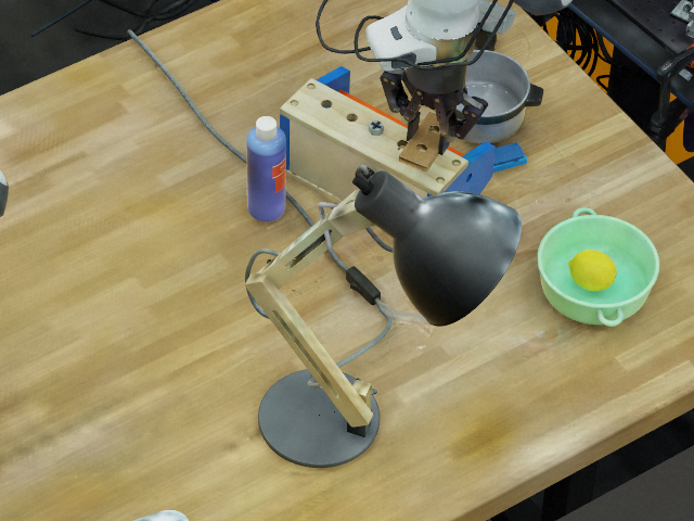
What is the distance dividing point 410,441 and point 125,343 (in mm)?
385

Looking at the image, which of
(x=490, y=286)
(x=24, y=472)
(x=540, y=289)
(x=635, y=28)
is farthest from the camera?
(x=635, y=28)

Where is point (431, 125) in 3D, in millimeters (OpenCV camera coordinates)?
(106, -171, 3399)

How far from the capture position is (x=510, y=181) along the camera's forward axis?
3.560 meters

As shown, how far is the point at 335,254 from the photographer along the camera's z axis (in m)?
3.455

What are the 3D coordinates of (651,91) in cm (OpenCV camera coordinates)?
(44.1, -24.4, 389.0)

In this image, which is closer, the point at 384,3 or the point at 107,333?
the point at 107,333

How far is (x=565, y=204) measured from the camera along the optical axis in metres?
3.535

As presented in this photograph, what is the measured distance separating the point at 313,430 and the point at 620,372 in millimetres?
396

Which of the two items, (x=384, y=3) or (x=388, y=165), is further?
(x=384, y=3)

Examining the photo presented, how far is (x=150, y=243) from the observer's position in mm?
3475

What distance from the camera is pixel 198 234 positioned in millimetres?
3487

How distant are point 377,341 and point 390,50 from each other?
380 millimetres

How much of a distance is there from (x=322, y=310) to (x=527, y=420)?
30.5 cm

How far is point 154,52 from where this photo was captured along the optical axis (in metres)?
3.704

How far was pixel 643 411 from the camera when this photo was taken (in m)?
3.313

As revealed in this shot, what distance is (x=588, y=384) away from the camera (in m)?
3.339
